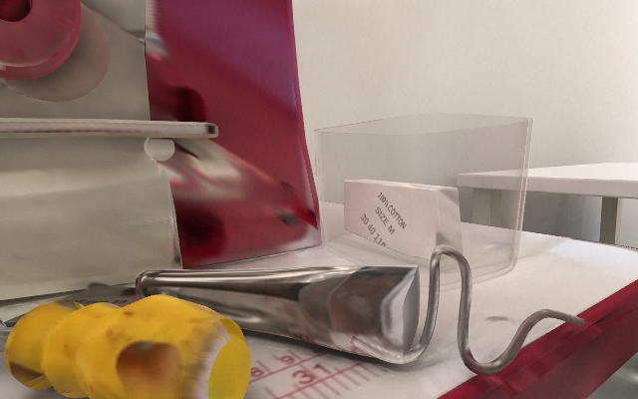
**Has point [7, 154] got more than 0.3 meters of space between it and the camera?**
No

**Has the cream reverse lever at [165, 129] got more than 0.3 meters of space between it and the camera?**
No

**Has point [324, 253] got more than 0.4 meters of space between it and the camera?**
No

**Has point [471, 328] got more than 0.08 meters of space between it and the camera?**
Yes

